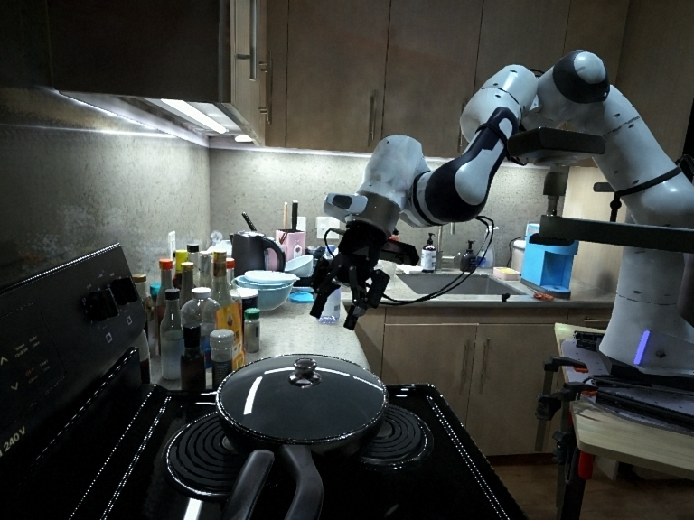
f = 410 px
deeper object, the glass lid at <330, 411> vs the frying pan at <310, 464> ... glass lid
camera proximity the spot at <254, 64> vs the spot at <213, 178> ... spot at <254, 64>
Euclidean the frying pan at <310, 464>–the spot at <213, 178> (centimeters) ... 180.3
